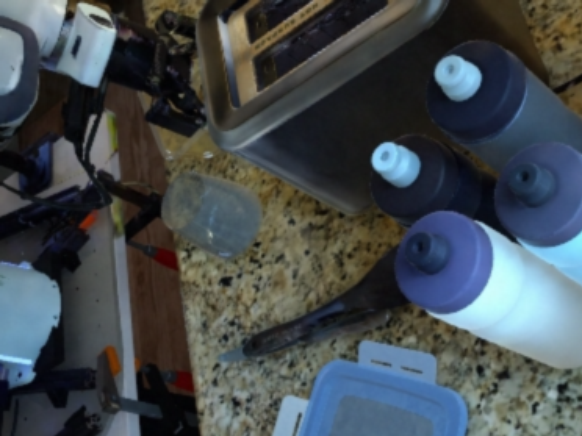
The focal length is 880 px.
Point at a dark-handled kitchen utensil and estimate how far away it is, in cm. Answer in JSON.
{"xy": [368, 296], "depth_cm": 84.8}
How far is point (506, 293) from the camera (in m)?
0.574
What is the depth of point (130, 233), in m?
1.346
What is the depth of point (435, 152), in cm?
61.2
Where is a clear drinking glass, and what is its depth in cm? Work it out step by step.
Position in the image: (224, 230)
Endpoints: (167, 189), (257, 234)
Apparent size = √((257 - 167)² + (234 - 189)²) = 101 px
Real size ≈ 10.9 cm
Depth = focal length × real size / apparent size = 880 × 10.9 / 101 = 95.0 cm
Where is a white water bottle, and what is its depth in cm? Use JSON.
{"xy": [562, 216], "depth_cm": 52.3}
